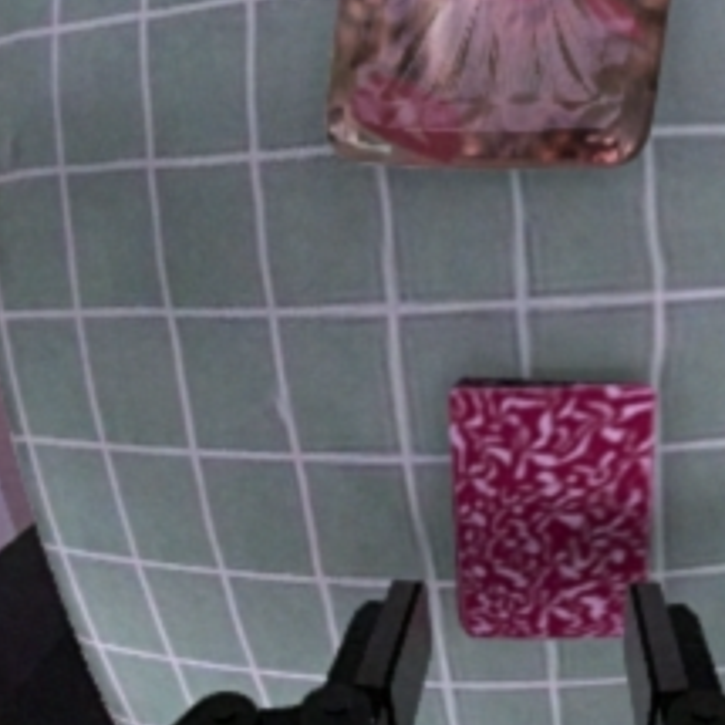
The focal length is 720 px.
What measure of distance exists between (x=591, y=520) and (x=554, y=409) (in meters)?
0.037

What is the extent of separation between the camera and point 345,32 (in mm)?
159

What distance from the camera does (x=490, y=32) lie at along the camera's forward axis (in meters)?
0.149

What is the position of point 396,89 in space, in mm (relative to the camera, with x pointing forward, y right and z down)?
(159, 6, -63)

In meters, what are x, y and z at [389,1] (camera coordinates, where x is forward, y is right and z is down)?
(0.152, 0.003, -0.083)

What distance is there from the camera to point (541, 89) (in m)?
0.150

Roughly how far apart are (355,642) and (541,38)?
5.36 inches

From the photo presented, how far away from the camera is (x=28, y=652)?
1.525 feet

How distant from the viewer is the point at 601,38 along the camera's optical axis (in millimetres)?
142

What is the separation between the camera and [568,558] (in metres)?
0.204

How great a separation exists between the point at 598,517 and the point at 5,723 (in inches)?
16.82

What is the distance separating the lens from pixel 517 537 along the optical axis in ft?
0.674

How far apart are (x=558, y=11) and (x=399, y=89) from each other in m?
0.041

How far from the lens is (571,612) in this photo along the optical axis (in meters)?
0.210

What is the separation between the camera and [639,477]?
191mm

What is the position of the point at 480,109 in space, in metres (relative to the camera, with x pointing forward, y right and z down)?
(0.156, 0.026, -0.058)
